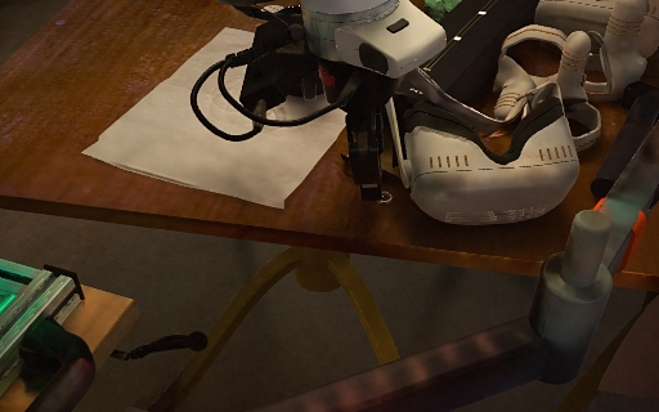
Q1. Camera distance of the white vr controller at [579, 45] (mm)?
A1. 780 millimeters

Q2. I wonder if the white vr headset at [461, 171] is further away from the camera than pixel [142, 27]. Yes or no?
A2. no

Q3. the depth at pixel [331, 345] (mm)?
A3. 1597 millimeters

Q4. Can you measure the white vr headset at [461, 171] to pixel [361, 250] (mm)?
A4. 139 millimeters

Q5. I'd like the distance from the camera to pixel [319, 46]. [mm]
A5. 613 millimeters

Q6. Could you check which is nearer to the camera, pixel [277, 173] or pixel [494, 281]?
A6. pixel [277, 173]

